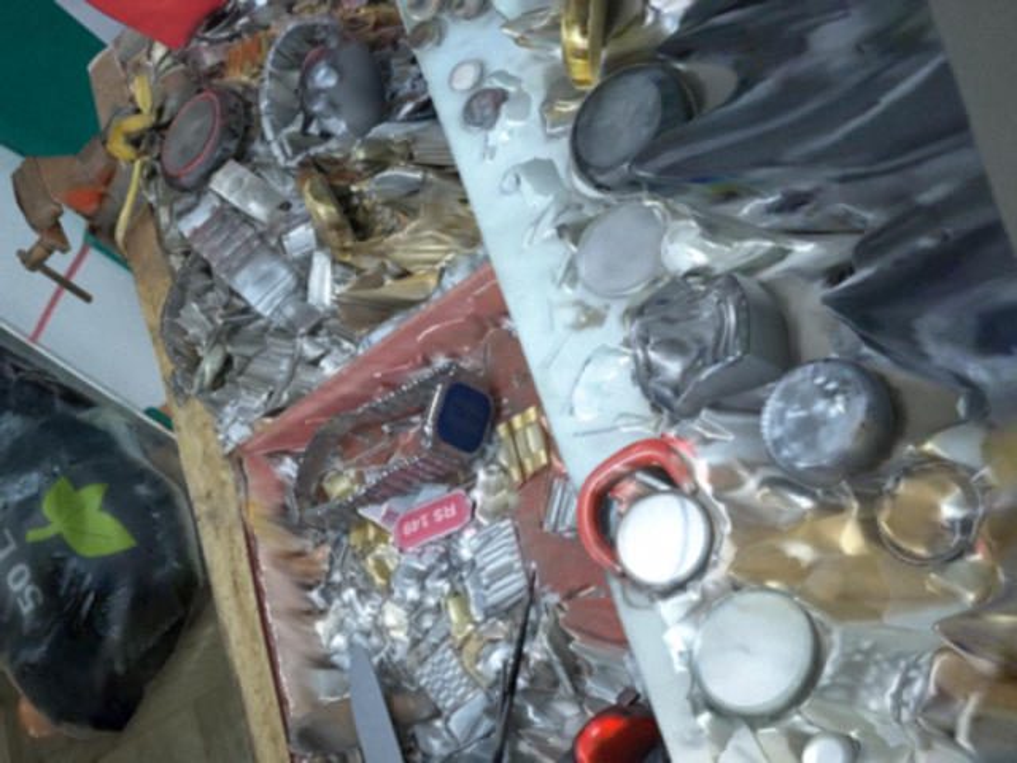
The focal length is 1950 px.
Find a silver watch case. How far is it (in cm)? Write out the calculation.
Location: (665, 550)
Edges: (587, 549), (694, 496)
Span in the image = sqrt((694 - 587)^2 + (549 - 496)^2) = 119 px
Real span: about 4.3 cm
Distance from the camera = focal length * real span / span in the image = 1950 * 4.3 / 119 = 70.5 cm
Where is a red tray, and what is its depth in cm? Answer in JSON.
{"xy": [394, 347], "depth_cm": 85.2}
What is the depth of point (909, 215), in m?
0.666
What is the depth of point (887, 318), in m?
0.650
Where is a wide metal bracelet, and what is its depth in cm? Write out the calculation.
Location: (245, 275)
Edges: (220, 275), (258, 237)
Span in the image = sqrt((258 - 220)^2 + (275 - 237)^2) = 54 px
Real span: about 2.6 cm
Distance from the camera = focal length * real span / span in the image = 1950 * 2.6 / 54 = 93.9 cm
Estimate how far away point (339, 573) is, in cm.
85.5
